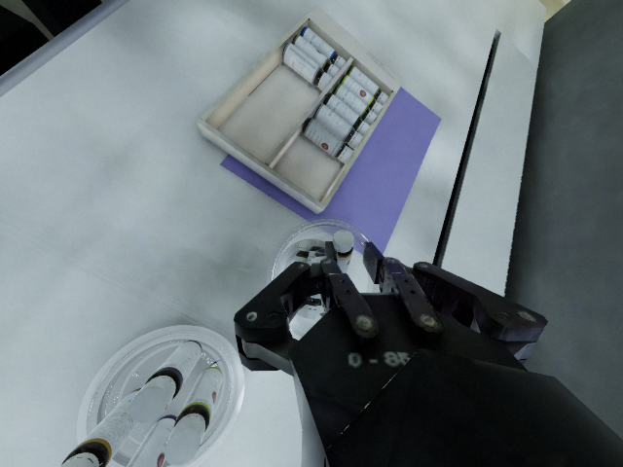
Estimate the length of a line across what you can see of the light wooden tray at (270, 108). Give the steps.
True span ≈ 18.3 cm
Edges: (254, 64), (357, 156)
Span in the image = √((357 − 254)² + (156 − 64)²) = 138 px
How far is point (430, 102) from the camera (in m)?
0.37
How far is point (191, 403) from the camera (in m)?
0.14
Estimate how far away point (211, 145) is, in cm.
23.7
